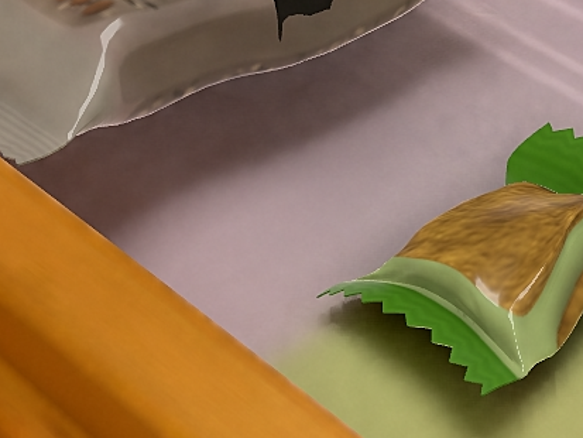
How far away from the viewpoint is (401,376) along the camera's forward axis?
0.202 meters

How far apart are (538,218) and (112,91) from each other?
0.054 metres

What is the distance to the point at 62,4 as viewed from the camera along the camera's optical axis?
20.1cm

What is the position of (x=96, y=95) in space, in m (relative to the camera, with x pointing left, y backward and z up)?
(0.023, -0.194, 0.015)

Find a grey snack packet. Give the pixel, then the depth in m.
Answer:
(20, 41), 0.202 m

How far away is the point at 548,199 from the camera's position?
0.667 feet

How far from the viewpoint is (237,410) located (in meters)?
0.119

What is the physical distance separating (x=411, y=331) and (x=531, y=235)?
2.1cm

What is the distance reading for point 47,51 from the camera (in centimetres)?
19.9

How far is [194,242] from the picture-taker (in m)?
0.219

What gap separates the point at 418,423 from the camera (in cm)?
19.7

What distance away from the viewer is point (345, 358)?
20.4 centimetres

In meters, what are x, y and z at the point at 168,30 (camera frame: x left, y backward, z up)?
(0.015, -0.200, 0.023)

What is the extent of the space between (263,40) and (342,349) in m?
0.041

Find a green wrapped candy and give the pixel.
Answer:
(453,271)
